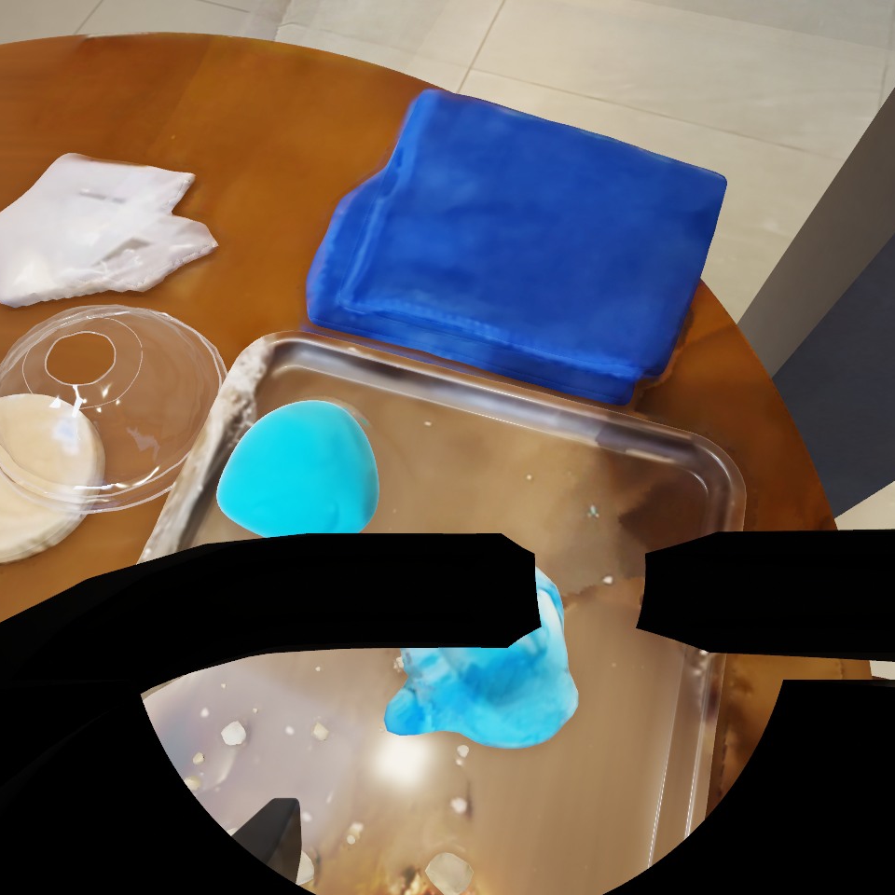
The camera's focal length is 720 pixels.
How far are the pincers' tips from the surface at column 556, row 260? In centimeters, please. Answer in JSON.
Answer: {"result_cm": 24.3}
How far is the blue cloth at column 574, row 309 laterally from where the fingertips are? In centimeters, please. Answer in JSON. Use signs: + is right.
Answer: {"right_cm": 3.8}
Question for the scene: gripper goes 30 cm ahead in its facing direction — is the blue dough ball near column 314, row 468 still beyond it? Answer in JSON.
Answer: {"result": false}
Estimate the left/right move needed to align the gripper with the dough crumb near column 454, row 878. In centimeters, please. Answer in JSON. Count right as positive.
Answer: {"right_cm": -1.2}
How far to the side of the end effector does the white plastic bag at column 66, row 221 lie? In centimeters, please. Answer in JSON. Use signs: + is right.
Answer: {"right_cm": -18.1}
